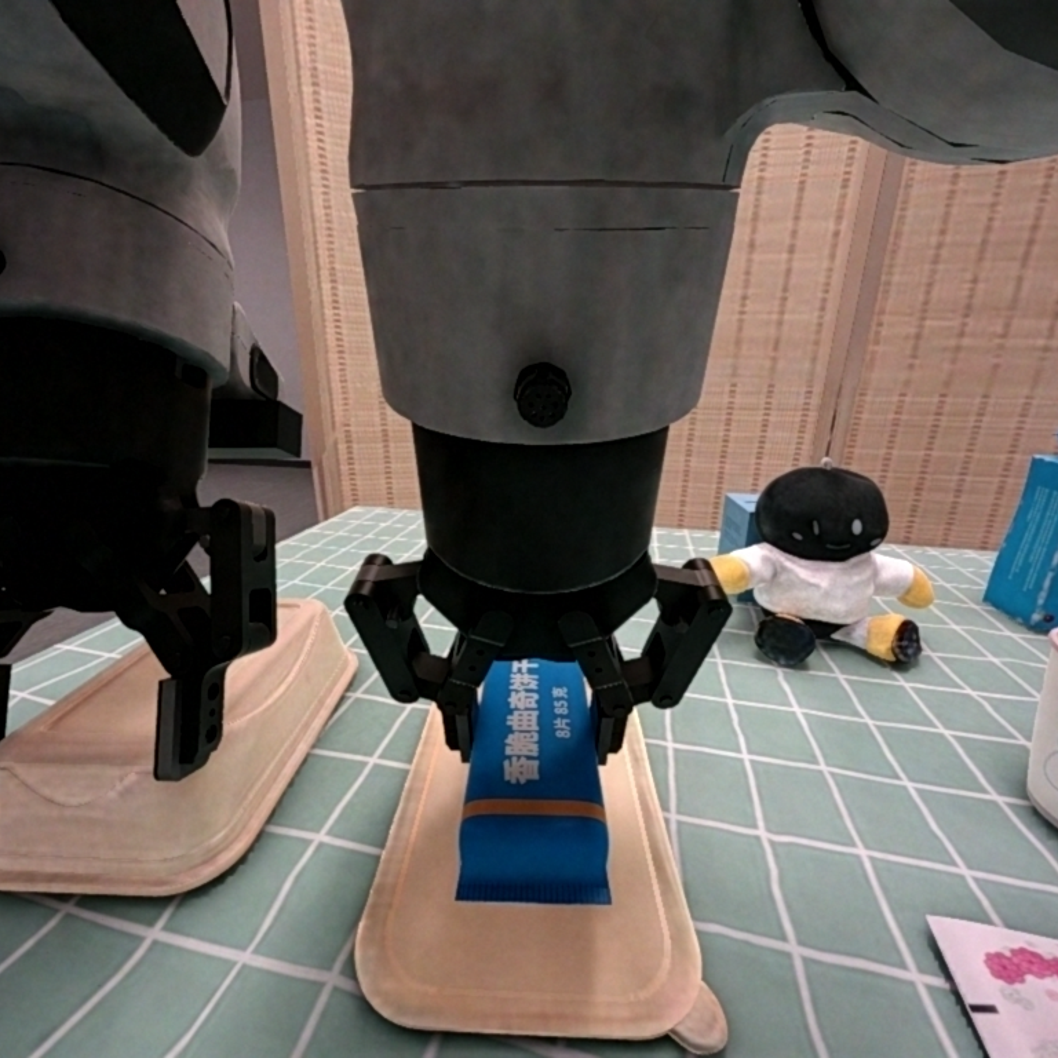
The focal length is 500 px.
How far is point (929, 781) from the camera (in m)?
0.255
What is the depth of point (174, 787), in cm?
19.3
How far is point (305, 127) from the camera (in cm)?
78.8
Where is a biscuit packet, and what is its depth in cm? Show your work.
Position in the image: (539, 736)
Edge pixels: (467, 781), (600, 781)
Size in pixels = 600 - 467 = 133 px
True size ≈ 5.0 cm
Distance from the camera = focal length * true size / size in pixels = 500 * 5.0 / 133 = 18.8 cm
